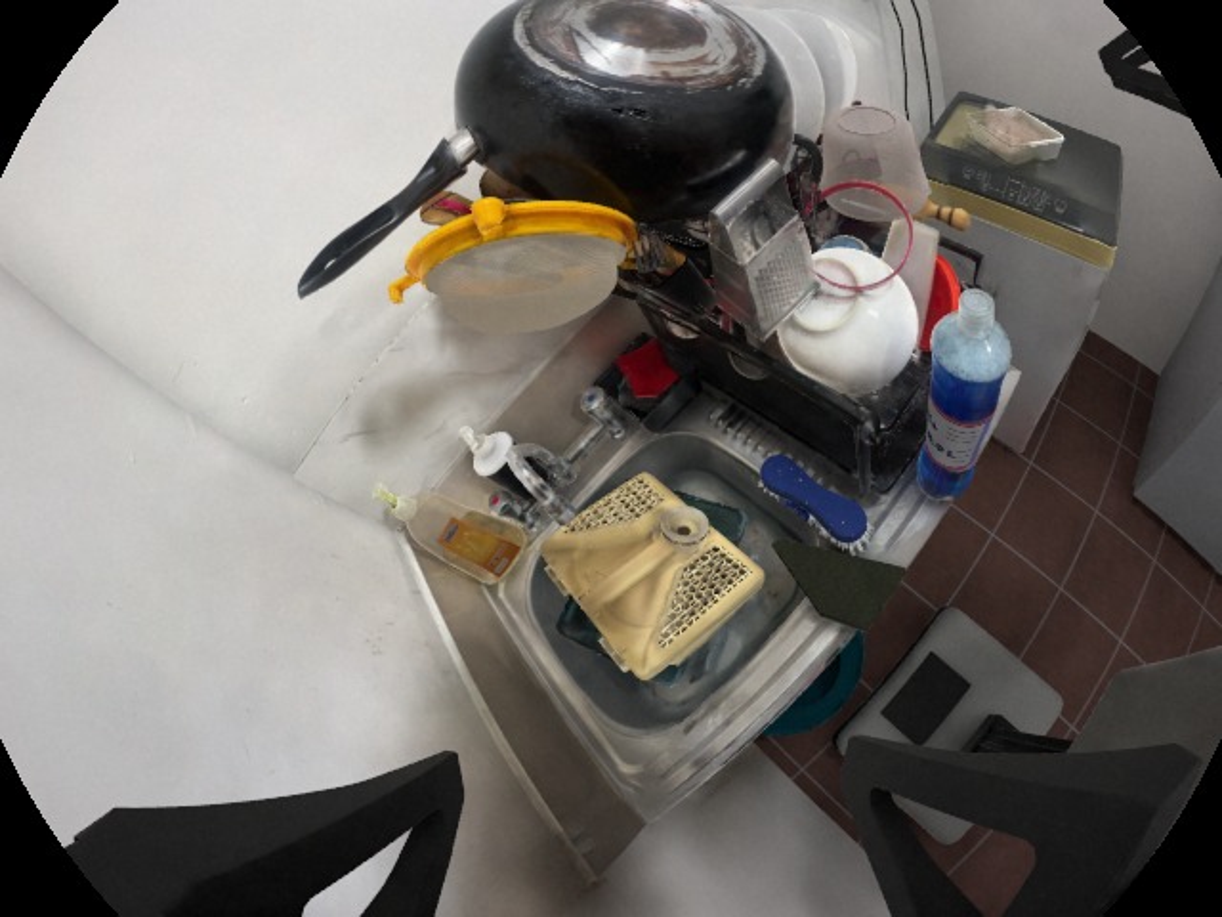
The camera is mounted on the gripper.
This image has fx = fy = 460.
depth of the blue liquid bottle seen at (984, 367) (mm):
272
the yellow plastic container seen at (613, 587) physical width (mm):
190
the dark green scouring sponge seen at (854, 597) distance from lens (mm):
457
